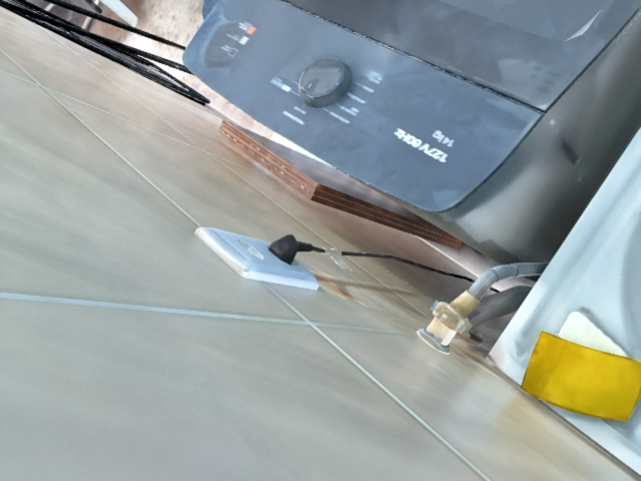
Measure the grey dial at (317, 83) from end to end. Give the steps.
True span: about 7.5 cm
Edge pixels: (299, 83), (351, 83)
Span in the image = 351 - 299 = 52 px
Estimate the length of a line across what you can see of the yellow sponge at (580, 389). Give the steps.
True span: about 7.5 cm
Edge pixels: (574, 412), (593, 348)
Span in the image = sqrt((593 - 574)^2 + (412 - 348)^2) = 67 px
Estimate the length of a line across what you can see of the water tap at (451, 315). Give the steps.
True span: about 7.5 cm
Edge pixels: (429, 345), (469, 292)
Span in the image = sqrt((469 - 429)^2 + (345 - 292)^2) = 66 px
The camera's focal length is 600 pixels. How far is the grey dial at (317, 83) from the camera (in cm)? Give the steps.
Depth = focal length * true span / span in the image = 600 * 7.5 / 52 = 86.5 cm
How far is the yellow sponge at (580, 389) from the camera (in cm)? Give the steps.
Depth = focal length * true span / span in the image = 600 * 7.5 / 67 = 67.2 cm
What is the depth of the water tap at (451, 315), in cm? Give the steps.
Depth = focal length * true span / span in the image = 600 * 7.5 / 66 = 68.2 cm
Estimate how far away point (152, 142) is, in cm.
89.8
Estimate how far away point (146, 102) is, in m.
1.29
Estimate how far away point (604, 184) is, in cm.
71.1
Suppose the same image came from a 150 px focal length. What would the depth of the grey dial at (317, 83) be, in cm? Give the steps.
Depth = focal length * true span / span in the image = 150 * 7.5 / 52 = 21.6 cm
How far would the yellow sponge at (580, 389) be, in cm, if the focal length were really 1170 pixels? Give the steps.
Depth = focal length * true span / span in the image = 1170 * 7.5 / 67 = 131.0 cm
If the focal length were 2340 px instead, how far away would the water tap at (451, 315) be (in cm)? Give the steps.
Depth = focal length * true span / span in the image = 2340 * 7.5 / 66 = 265.9 cm
